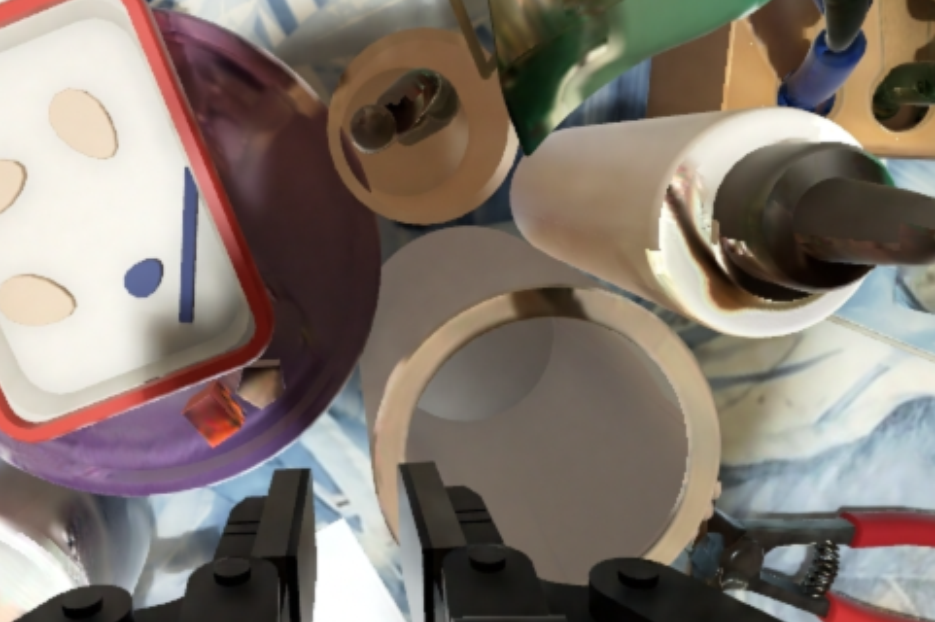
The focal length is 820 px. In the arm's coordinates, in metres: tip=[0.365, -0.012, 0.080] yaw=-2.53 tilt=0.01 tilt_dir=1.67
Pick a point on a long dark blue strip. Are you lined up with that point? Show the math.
Long dark blue strip: at (187, 315)
Going straight down, the gripper lands at: (348, 334)
Gap right in the image: about -0.054 m
Gap up in the image: about 0.016 m
Image right, in the arm's axes = (cos(yaw), sin(yaw)) = (cos(-2.53), sin(-2.53)) = (-0.819, -0.574)
Image up, in the arm's axes = (-sin(yaw), cos(yaw)) = (0.574, -0.819)
Move = gap right * image right + gap up * image up = -0.054 * (-0.819, -0.574) + 0.016 * (0.574, -0.819) = (0.053, 0.018) m
New position = tip + move = (0.365, -0.012) + (0.053, 0.018) = (0.418, 0.006) m
Distance to move = sqrt(0.053^2 + 0.018^2) = 0.056 m
Lined up (within 0.02 m)? 0.056 >= 0.02, so no
